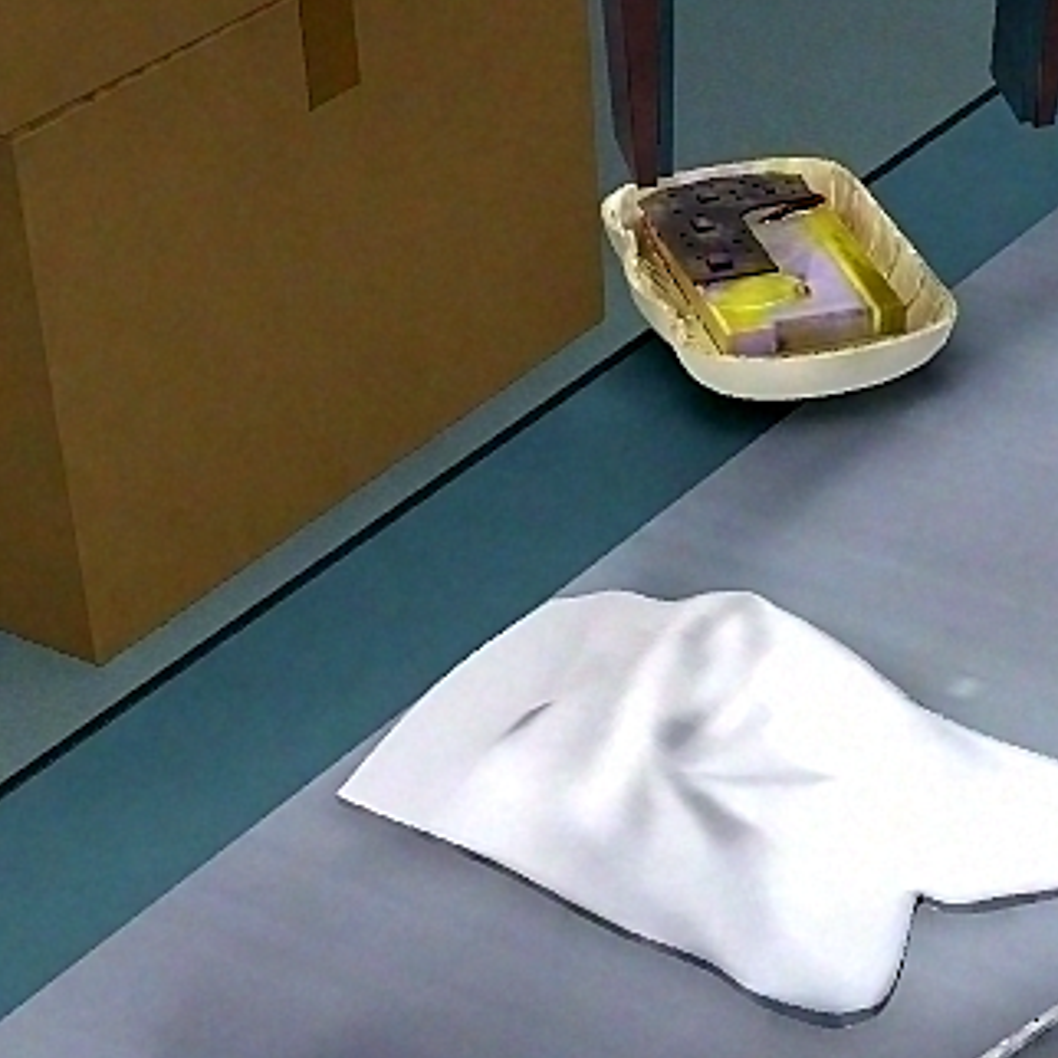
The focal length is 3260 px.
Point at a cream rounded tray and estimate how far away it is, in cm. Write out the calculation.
Pixel: (731, 303)
Edges: (642, 312), (909, 245)
Apparent size = √((909 − 642)² + (312 − 245)²) = 275 px
True size ≈ 6.0 cm
Distance from the camera = focal length × true size / apparent size = 3260 × 6.0 / 275 = 71.1 cm
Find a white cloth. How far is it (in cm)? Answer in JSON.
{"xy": [734, 796], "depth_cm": 55.5}
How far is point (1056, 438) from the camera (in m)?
0.659
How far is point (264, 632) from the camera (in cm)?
62.3
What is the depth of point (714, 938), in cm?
52.6
